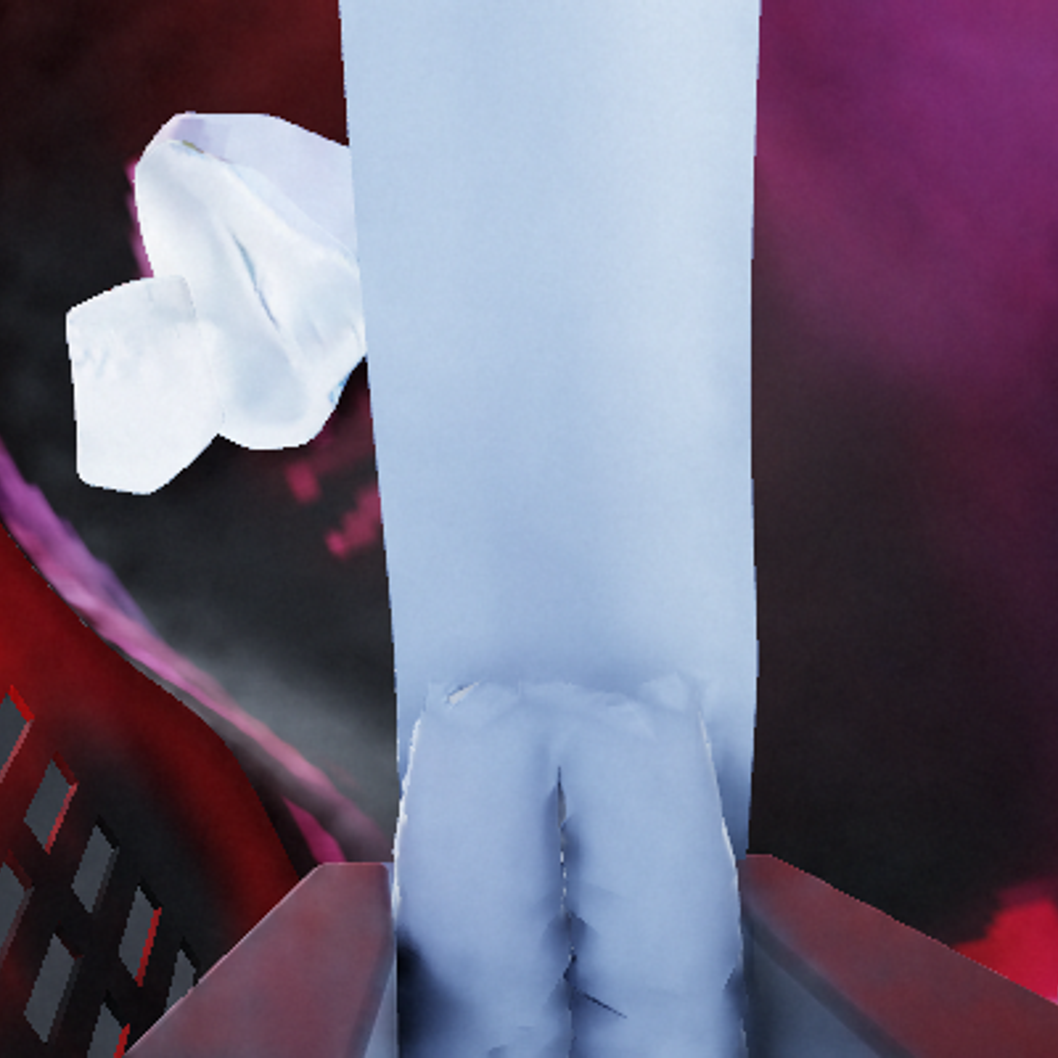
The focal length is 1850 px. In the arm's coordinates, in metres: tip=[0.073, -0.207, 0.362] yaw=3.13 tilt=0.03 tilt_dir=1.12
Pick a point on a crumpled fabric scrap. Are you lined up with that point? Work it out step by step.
Crumpled fabric scrap: pixel (271, 242)
Spot straight below the gripper: (397, 208)
Gap right in the image: about -0.027 m
Gap up in the image: about -0.005 m
Image right, in the arm's axes = (cos(yaw), sin(yaw)) = (cos(3.13), sin(3.13)) = (-1.000, 0.012)
Image up, in the arm's axes = (-sin(yaw), cos(yaw)) = (-0.012, -1.000)
Move = gap right * image right + gap up * image up = -0.027 * (-1.000, 0.012) + (-0.005) * (-0.012, -1.000) = (0.027, 0.005) m
New position = tip + move = (0.073, -0.207) + (0.027, 0.005) = (0.100, -0.202) m
Length of the move = sqrt(0.027^2 + 0.005^2) = 0.027 m
Lined up (within 0.02 m)? 0.027 >= 0.02, so no
